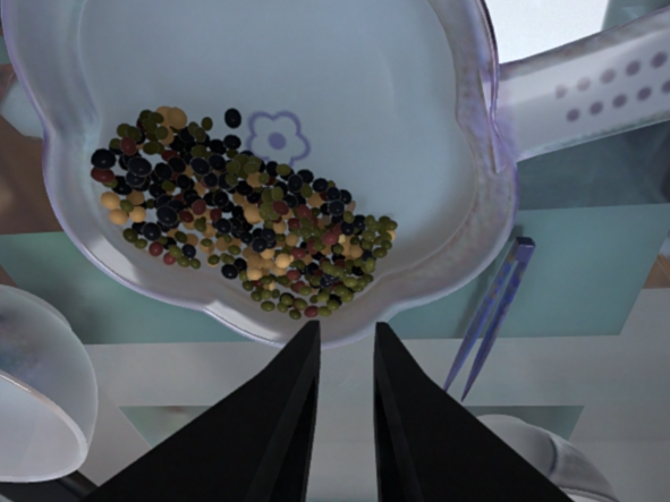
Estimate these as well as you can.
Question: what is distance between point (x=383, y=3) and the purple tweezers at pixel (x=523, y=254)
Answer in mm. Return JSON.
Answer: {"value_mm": 104}

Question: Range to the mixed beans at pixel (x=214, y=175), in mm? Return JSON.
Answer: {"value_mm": 142}

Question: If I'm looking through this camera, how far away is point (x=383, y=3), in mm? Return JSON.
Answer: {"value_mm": 124}

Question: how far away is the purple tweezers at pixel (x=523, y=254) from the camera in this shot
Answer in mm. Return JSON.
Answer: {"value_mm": 167}

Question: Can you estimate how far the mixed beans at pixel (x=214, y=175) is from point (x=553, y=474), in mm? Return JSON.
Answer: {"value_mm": 198}

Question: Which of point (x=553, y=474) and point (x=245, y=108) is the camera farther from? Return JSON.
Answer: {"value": "point (x=553, y=474)"}

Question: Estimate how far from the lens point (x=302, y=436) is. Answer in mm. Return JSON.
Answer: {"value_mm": 96}

